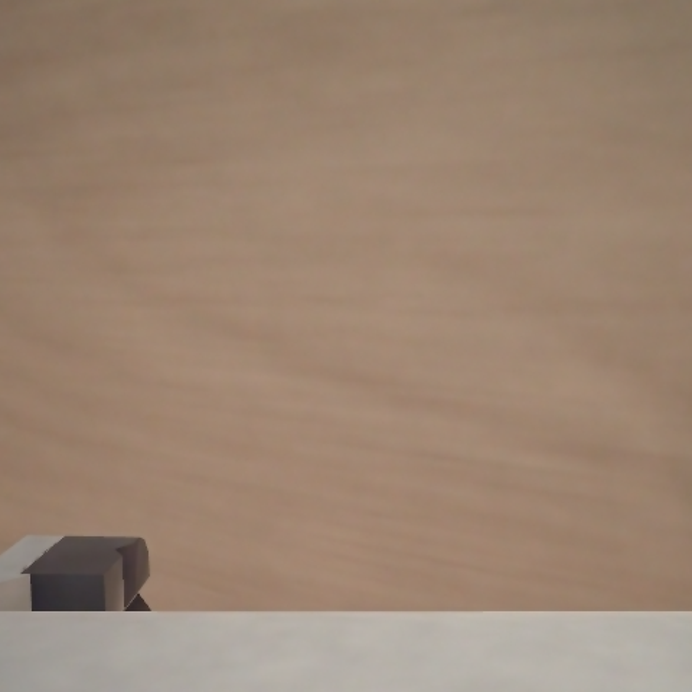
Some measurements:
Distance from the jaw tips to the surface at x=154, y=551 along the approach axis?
The gripper's remaining advance to be level with the surface at x=154, y=551 is 79 mm.

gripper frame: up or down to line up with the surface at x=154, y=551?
In the end effector's frame, the vertical direction toward the surface at x=154, y=551 is down.

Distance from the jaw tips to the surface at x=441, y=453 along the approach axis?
The gripper's remaining advance to be level with the surface at x=441, y=453 is 28 mm.

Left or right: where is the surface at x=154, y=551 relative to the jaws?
The lateral correction needed for the surface at x=154, y=551 is to the left.

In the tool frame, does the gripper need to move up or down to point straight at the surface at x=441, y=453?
In the gripper frame, pointing straight at the surface at x=441, y=453 requires the gripper to move up.

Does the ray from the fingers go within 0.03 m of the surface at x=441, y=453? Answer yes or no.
yes

